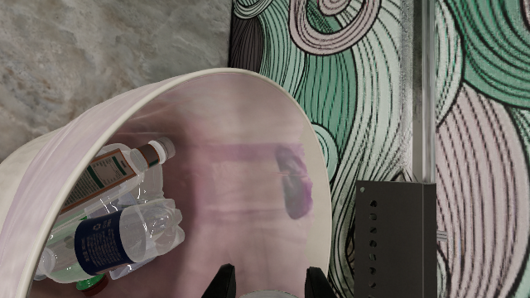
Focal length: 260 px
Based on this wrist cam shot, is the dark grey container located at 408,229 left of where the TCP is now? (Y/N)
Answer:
N
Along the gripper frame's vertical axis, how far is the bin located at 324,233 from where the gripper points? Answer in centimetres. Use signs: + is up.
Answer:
-13
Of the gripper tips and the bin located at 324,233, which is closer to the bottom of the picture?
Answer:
the gripper tips
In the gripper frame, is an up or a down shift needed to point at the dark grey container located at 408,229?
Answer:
down
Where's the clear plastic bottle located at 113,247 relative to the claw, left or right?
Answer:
left
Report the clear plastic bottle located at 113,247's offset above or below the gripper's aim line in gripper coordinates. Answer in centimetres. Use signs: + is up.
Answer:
-11
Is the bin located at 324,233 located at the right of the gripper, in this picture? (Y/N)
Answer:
Y
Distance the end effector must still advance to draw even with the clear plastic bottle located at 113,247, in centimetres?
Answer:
10
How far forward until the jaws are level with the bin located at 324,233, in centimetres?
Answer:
15
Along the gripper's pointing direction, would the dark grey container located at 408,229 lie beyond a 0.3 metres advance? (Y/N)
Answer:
N
